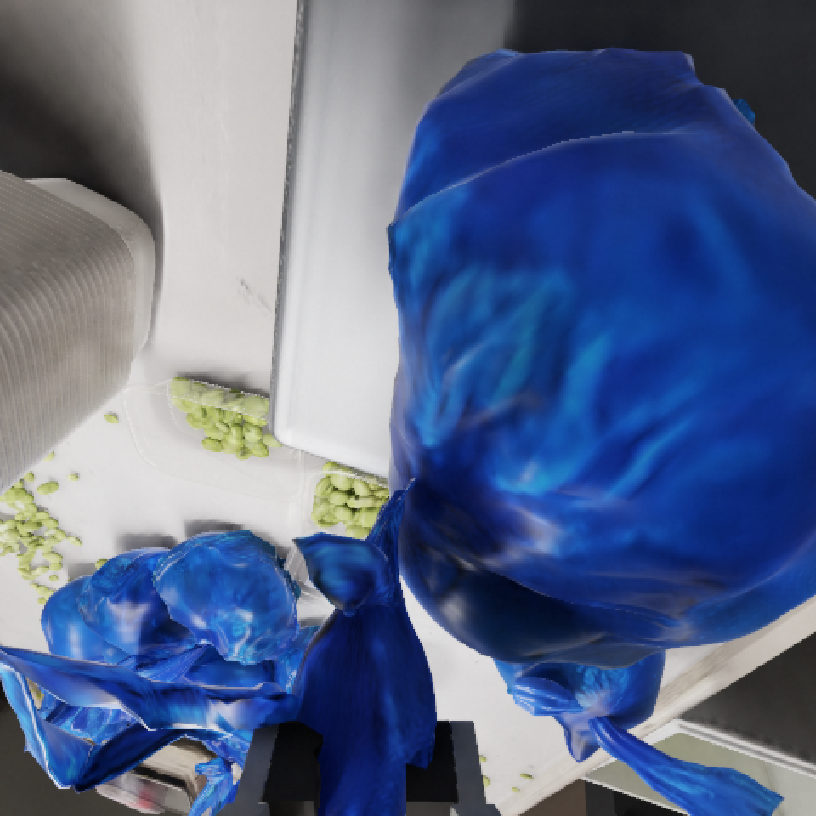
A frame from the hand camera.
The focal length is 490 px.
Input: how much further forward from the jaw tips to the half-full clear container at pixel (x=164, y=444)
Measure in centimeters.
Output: About 36.6 cm, forward only.
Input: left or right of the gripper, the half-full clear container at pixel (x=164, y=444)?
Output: It's left for the half-full clear container at pixel (x=164, y=444).
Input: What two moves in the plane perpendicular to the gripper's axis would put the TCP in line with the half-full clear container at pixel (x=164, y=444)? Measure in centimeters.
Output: To line the gripper up with the half-full clear container at pixel (x=164, y=444) in its own frame, it should move 22.6 cm left and 10.2 cm down.
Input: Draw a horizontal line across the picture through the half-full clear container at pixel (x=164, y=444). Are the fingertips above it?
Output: No.
